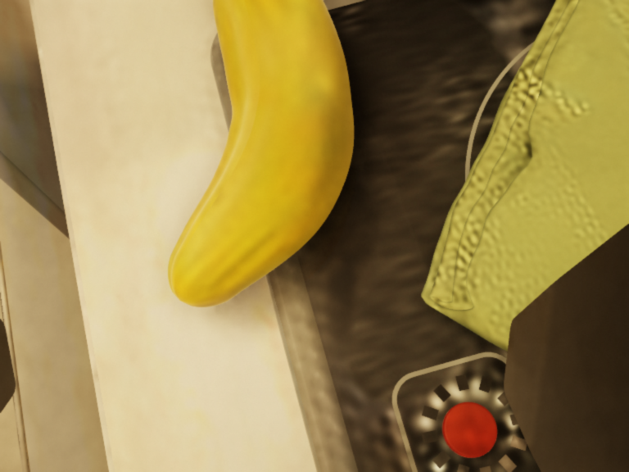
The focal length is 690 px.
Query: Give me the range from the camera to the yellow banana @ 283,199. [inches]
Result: about 5.7 inches
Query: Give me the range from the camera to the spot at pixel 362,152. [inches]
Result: about 6.8 inches
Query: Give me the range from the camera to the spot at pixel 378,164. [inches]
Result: about 6.8 inches
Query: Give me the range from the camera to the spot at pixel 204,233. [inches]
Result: about 5.7 inches
